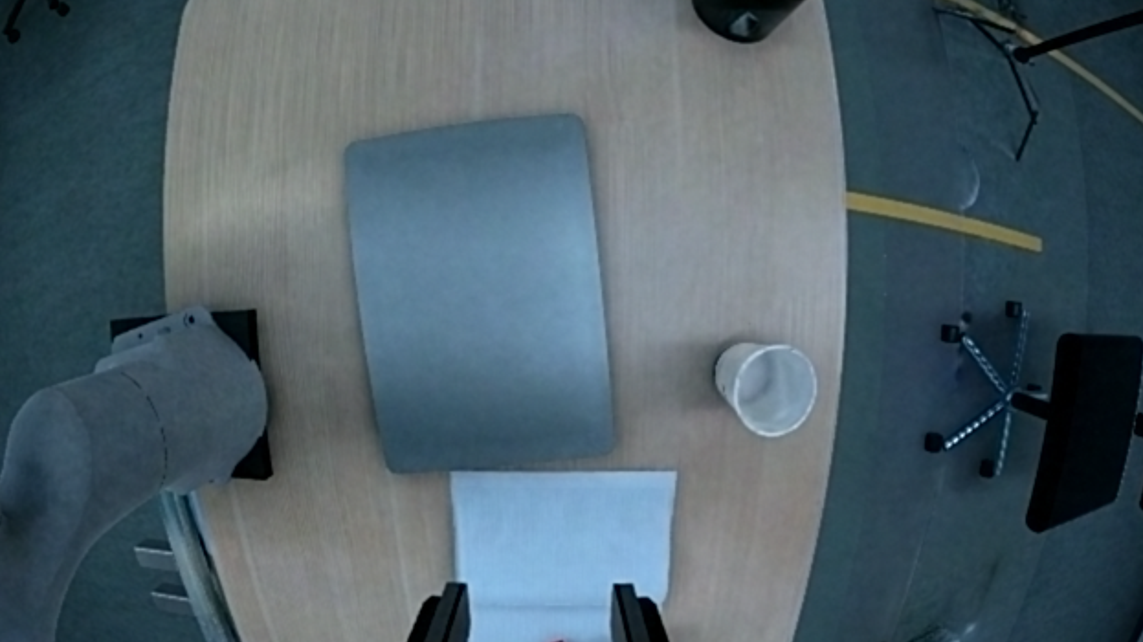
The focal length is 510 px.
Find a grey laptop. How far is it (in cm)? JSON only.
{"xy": [463, 268], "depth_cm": 41.9}
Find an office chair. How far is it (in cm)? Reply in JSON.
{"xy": [1096, 424], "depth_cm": 71.1}
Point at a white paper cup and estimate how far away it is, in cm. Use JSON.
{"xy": [775, 371], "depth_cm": 43.9}
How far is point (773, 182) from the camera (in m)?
0.416
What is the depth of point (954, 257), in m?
1.103
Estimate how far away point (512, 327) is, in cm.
43.2
